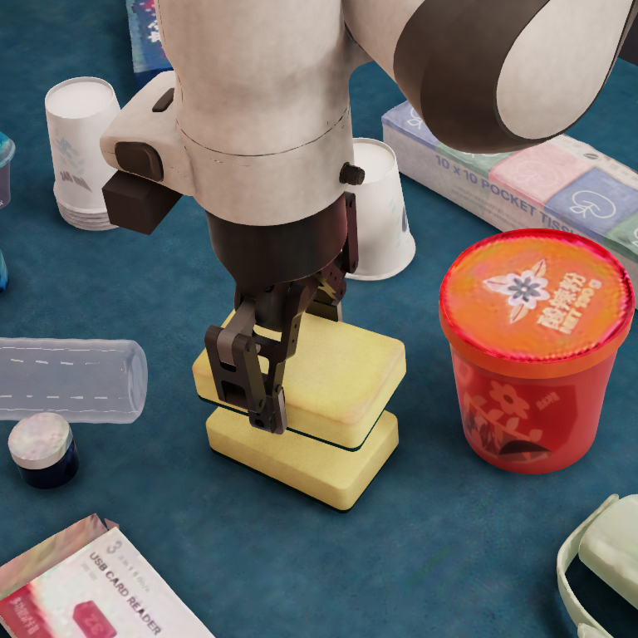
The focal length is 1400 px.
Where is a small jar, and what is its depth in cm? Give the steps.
Pixel: (36, 481)
Edge pixels: (24, 481), (78, 456)
Size in pixels = sqrt((78 - 24)^2 + (481 - 456)^2) = 60 px
Real size ≈ 3.9 cm
Depth = focal length * real size / size in pixels = 1400 * 3.9 / 60 = 91.0 cm
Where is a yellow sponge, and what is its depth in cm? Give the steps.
Pixel: (346, 393)
Edge pixels: (319, 441), (359, 327)
Size in pixels = sqrt((359 - 319)^2 + (441 - 327)^2) = 121 px
Real size ≈ 7.6 cm
Depth = focal length * real size / size in pixels = 1400 * 7.6 / 121 = 87.9 cm
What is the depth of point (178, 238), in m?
1.088
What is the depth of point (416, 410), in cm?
94.7
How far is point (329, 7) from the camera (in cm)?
64.0
